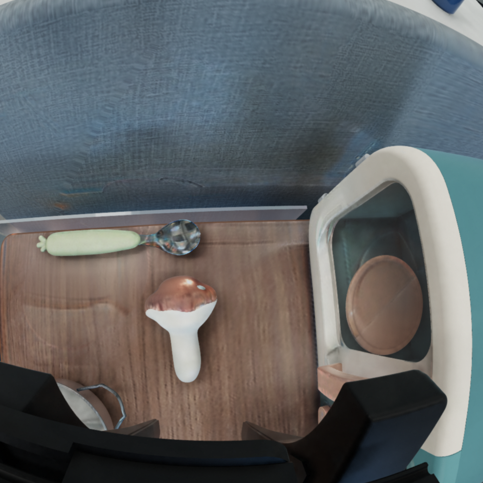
In the wrist-mounted camera's picture, how far above or below the tool's aim does the green handled spoon at pixel 75,244 appear?
70 mm up

In the wrist view, how should the gripper be shifted to sit in line with point 337,191?
94 mm right / 115 mm up

Along the tool's pointing axis, how far past the tip is the green handled spoon at pixel 75,244?
Roughly 117 mm

